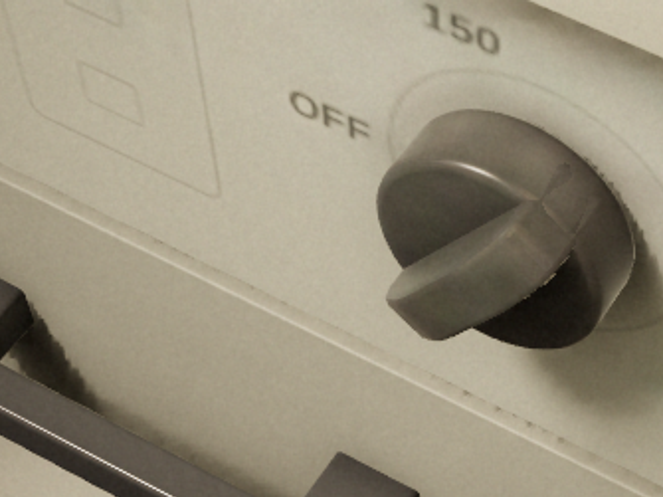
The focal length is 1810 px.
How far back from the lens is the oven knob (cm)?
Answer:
Approx. 26.2 centimetres.
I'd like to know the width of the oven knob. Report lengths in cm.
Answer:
Approx. 4.0 centimetres.
